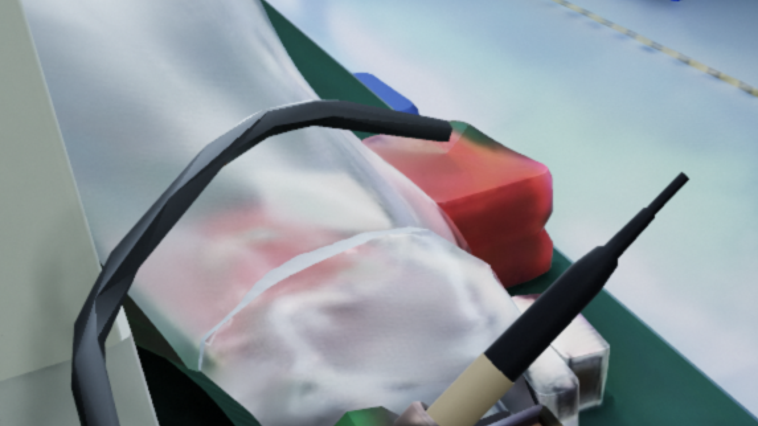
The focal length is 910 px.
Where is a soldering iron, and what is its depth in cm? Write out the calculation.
Pixel: (548, 327)
Edge pixels: (549, 287), (578, 315)
Size in pixels = √((578 - 549)² + (315 - 287)²) = 40 px
Actual size ≈ 1.5 cm
Depth = focal length · actual size / size in pixels = 910 · 1.5 / 40 = 34.1 cm
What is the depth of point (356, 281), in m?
0.51
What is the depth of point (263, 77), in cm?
69.0
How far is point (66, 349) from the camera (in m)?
0.22
